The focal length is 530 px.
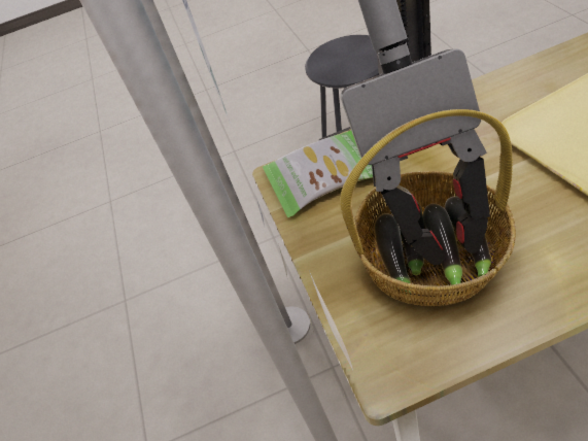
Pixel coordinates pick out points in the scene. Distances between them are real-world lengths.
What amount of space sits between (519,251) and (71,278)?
178.7 centimetres

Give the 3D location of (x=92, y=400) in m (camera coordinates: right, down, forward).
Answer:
(-0.655, 0.584, 1.721)

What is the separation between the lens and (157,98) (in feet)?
0.77

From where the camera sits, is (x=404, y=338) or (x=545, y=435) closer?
(x=404, y=338)

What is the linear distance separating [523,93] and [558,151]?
202 mm

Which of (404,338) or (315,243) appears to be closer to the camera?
(404,338)

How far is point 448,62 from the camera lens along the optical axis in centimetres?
71.3

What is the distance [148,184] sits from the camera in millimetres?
2411

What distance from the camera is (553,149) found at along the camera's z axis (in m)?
0.99

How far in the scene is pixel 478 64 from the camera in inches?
97.35

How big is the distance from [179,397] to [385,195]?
3.852 ft

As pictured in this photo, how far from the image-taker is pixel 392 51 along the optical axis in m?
0.71

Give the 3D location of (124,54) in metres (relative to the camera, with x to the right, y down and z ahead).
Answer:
(-0.070, -0.069, 0.219)

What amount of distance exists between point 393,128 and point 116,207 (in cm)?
186.1

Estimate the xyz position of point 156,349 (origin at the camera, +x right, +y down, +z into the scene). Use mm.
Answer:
(-469, 440, 1797)

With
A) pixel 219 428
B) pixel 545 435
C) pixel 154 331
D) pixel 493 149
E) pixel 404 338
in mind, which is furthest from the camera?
pixel 154 331

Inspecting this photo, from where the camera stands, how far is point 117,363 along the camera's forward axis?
1795 millimetres

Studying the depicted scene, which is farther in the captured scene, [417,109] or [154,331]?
[154,331]

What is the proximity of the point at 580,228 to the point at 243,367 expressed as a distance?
44.38 inches

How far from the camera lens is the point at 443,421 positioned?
1.42 metres

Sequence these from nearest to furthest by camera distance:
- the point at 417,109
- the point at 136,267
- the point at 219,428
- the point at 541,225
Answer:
the point at 417,109
the point at 541,225
the point at 219,428
the point at 136,267

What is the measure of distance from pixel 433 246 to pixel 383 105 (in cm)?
22.7

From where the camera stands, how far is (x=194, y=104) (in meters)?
1.09
